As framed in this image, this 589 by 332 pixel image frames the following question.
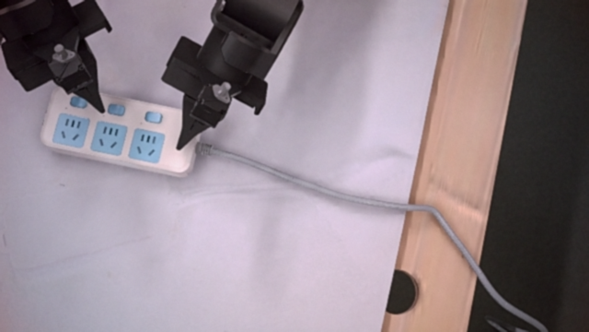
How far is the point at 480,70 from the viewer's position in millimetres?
817

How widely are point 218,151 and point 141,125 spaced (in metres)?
0.088

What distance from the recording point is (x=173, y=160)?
725 millimetres

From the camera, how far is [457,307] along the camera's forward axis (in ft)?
2.487

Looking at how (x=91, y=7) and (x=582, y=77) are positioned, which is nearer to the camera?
(x=91, y=7)

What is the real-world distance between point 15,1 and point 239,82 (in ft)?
0.701

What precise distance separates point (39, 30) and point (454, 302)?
20.45 inches

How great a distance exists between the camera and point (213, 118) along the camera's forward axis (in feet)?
1.917

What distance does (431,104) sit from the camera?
0.805 meters

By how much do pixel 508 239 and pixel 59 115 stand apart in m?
1.002

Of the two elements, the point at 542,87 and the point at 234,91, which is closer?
the point at 234,91

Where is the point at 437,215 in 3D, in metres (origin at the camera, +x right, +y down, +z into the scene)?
(0.163, 0.056, 0.763)

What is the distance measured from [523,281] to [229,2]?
1.023 meters

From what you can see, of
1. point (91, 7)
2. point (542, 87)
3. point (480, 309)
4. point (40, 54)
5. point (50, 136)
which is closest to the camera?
point (40, 54)

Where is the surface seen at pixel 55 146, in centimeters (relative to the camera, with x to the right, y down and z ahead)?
(-25.8, -2.1, 72.2)

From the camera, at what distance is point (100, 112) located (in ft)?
2.313

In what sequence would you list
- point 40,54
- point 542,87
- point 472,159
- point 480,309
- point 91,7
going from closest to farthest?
point 40,54, point 91,7, point 472,159, point 480,309, point 542,87

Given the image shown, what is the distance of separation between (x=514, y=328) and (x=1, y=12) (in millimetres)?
810

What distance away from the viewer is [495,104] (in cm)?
80.9

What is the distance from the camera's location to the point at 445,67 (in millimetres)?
815

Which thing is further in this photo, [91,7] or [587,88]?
[587,88]

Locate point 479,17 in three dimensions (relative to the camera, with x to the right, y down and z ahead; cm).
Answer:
(22.9, -18.5, 83.1)

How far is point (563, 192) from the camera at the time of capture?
1434 millimetres
